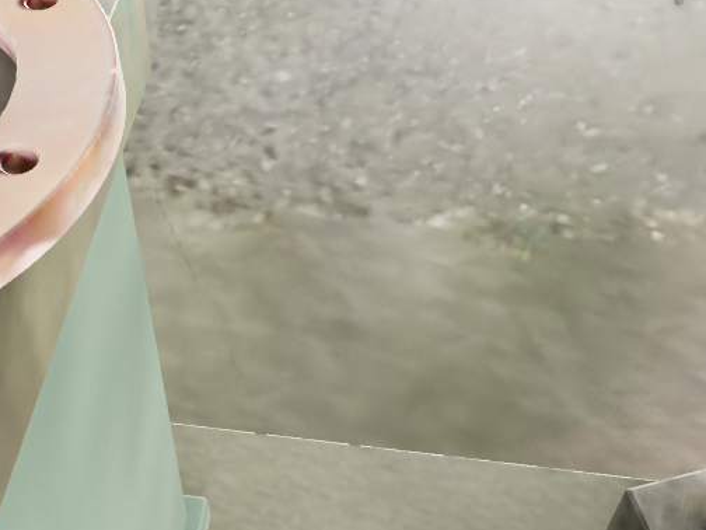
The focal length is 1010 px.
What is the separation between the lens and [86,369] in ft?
1.79

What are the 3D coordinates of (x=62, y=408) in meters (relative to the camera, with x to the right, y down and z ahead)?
(-0.150, 0.074, 0.507)

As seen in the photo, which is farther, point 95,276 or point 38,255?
point 95,276

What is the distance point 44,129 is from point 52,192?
0.04 metres

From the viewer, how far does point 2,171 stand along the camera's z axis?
37.1cm

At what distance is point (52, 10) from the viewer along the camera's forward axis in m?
0.44

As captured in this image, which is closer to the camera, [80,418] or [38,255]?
[38,255]

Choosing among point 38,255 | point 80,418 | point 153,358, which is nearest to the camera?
point 38,255

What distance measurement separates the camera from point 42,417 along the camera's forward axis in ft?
1.56

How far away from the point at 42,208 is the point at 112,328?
0.803 ft

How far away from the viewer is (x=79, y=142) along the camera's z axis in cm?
38.3

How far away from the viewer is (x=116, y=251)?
1.940ft

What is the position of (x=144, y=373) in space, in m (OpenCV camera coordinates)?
(-0.145, 0.076, 0.691)

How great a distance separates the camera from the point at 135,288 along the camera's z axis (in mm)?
644

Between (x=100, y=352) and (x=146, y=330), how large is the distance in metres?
0.11

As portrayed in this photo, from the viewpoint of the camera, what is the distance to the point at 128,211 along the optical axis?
24.03 inches

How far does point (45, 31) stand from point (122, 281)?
21.1 centimetres

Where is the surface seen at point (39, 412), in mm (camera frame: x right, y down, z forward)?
(-151, 71, 472)

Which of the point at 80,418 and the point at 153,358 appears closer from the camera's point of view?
the point at 80,418

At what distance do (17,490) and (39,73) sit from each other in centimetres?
18.9

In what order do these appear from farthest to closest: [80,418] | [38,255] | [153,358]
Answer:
[153,358]
[80,418]
[38,255]

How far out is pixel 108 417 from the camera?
0.60 m

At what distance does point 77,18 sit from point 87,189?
9.7cm
